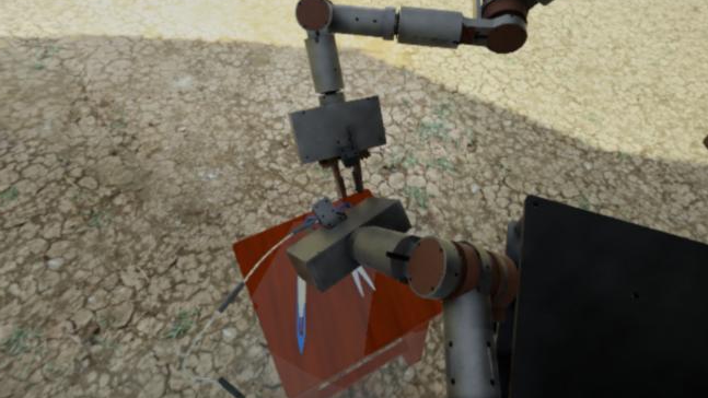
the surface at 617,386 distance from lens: 51.0 centimetres
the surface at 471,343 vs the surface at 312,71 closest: the surface at 471,343
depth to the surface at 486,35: 59.4 centimetres
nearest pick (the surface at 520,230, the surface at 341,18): the surface at 341,18
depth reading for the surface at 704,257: 60.9 centimetres
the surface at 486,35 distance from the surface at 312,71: 28.6 centimetres
